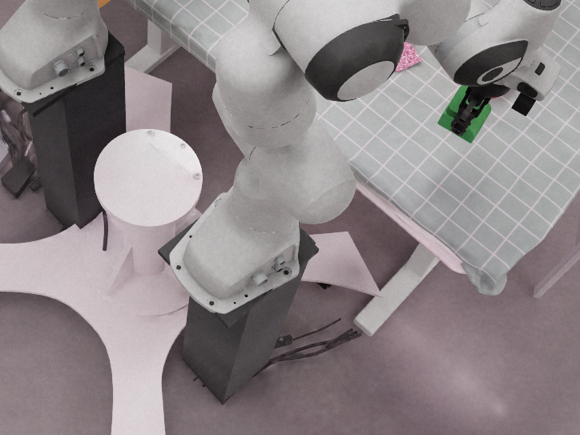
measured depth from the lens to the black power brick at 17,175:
2.44 m
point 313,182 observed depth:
1.31 m
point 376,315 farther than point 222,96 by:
1.26 m
